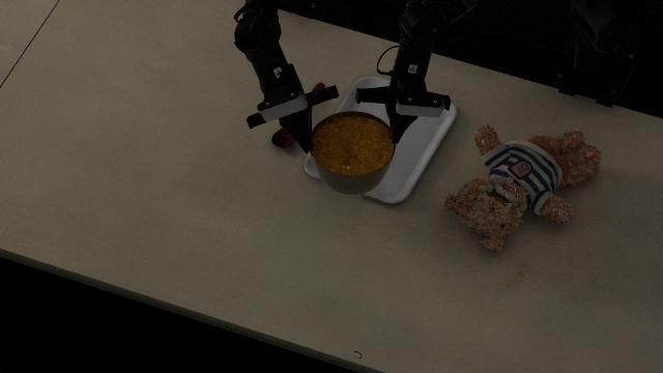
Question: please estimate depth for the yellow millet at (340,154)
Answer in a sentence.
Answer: The distance between the lens and the yellow millet at (340,154) is 4.52 meters.

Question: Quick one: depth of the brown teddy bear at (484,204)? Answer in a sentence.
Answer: The brown teddy bear at (484,204) has a depth from the camera of 4.48 meters.

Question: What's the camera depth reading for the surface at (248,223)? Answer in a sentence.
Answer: The estimated depth of the surface at (248,223) from the camera is 4.59 meters.

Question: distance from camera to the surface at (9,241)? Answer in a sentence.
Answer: The surface at (9,241) is at a depth of 4.57 meters.

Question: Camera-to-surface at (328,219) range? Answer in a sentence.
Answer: The surface at (328,219) has a depth from the camera of 4.59 meters.

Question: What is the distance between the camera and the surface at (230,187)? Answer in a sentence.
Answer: The surface at (230,187) lies at roughly 4.64 meters from the camera.

